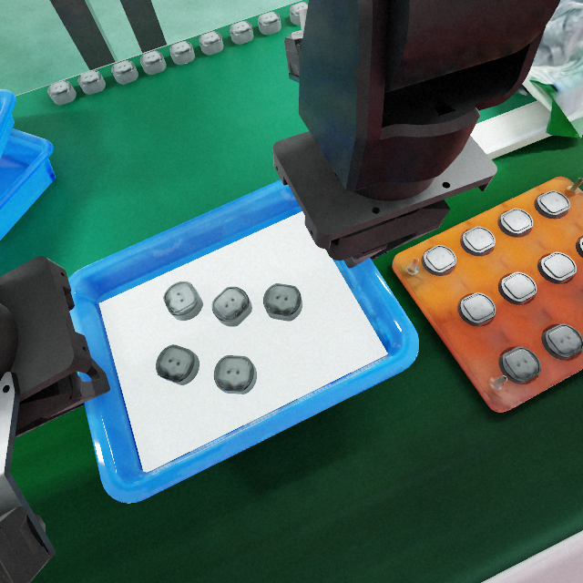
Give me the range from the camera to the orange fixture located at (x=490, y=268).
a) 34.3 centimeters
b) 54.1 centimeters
a
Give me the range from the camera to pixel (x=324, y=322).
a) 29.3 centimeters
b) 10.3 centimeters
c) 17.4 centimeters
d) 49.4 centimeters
a
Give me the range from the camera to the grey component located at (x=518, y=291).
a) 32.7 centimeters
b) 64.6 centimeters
a
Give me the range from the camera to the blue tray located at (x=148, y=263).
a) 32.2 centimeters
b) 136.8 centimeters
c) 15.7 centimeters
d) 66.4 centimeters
a
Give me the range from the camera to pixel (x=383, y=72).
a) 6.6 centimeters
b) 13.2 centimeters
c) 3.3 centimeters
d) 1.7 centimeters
b
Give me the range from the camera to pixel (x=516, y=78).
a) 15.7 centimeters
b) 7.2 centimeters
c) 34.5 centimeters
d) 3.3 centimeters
a
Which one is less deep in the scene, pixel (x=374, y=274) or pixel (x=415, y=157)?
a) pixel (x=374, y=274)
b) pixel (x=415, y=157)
b
